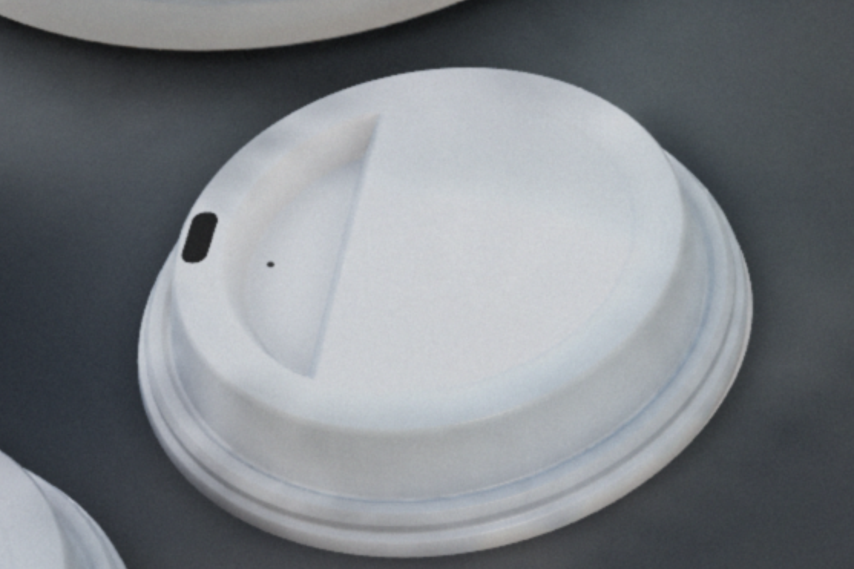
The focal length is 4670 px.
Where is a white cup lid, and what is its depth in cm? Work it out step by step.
Location: (486, 335)
Edges: (145, 411), (726, 217)
Span in the image = sqrt((726 - 145)^2 + (411 - 217)^2) = 613 px
Real span ≈ 9.1 cm
Distance = focal length * real span / span in the image = 4670 * 9.1 / 613 = 69.3 cm
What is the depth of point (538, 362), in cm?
66.8
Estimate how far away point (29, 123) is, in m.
0.74
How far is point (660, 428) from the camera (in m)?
0.67
